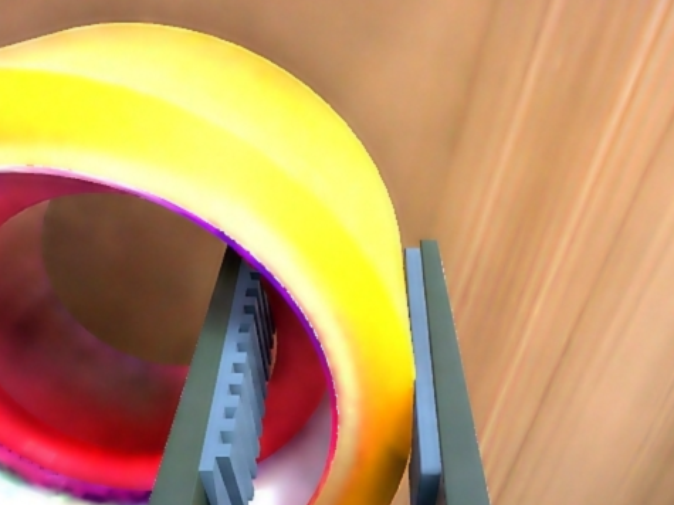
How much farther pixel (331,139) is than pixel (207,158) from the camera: 2.8 cm.
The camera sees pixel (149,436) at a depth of 14.3 cm.
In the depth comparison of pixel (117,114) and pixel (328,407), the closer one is pixel (117,114).
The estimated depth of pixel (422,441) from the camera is 9.2 cm.
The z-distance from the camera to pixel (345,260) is 8.9 cm.
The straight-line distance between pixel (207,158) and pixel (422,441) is 5.1 cm.
